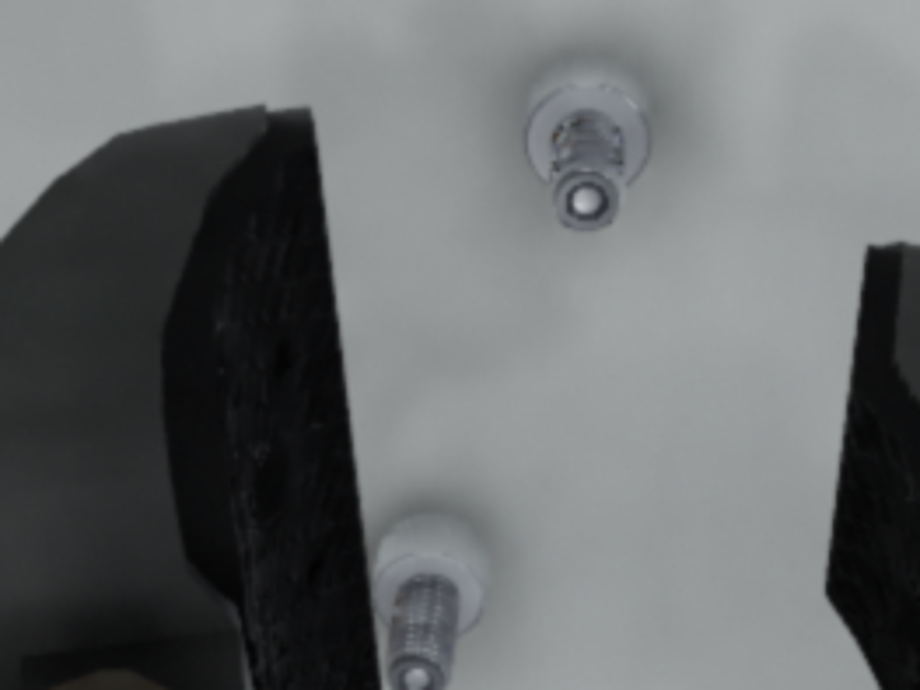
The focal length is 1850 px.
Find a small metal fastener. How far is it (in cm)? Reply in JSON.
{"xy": [610, 110], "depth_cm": 18.4}
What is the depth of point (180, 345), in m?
0.086
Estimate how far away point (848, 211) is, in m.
0.197
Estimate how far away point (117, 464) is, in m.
0.083
